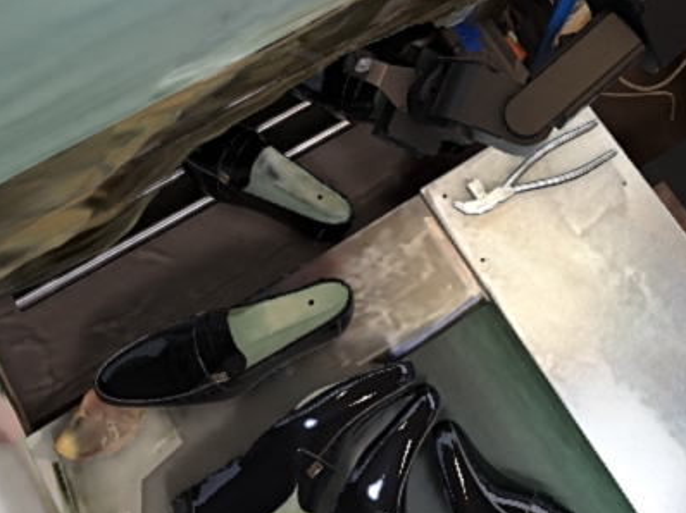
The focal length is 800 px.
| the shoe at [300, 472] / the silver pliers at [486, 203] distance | 33cm |
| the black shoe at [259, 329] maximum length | 26cm |
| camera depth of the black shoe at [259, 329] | 77cm |
